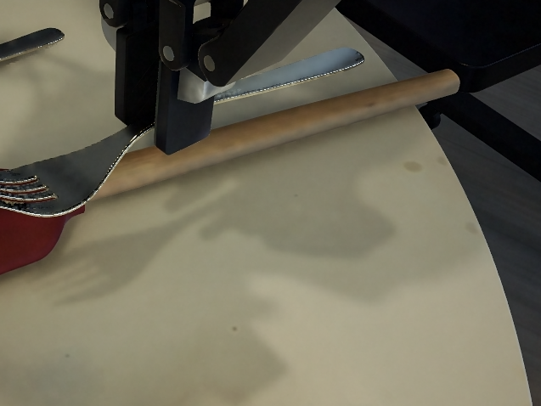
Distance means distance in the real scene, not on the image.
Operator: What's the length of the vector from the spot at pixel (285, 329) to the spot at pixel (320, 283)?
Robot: 3.1 cm.
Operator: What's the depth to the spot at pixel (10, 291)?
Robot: 35.6 cm.
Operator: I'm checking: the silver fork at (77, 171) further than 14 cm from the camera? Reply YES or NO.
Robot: YES.
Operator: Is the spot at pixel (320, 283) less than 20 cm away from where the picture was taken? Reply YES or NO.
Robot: NO.
